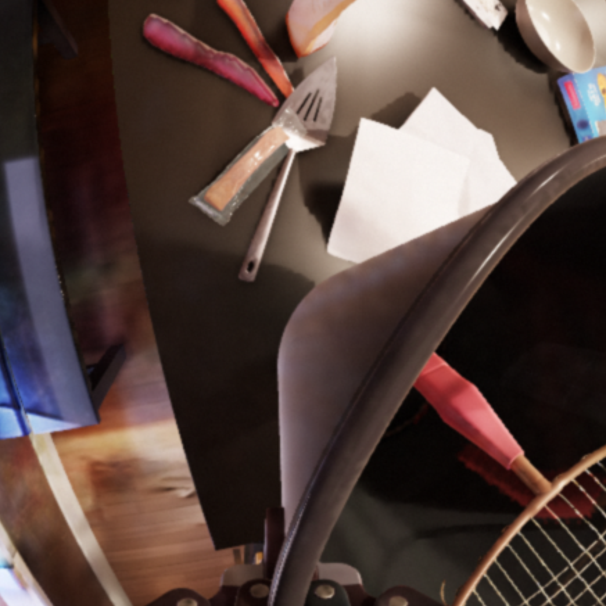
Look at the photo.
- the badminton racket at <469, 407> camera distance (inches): 8
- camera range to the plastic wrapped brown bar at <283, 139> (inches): 16
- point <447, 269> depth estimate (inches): 3
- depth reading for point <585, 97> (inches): 19
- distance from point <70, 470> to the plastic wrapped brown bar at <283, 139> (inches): 51
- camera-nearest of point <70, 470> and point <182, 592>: point <182, 592>
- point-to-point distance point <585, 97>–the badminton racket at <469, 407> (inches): 24
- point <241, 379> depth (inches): 18
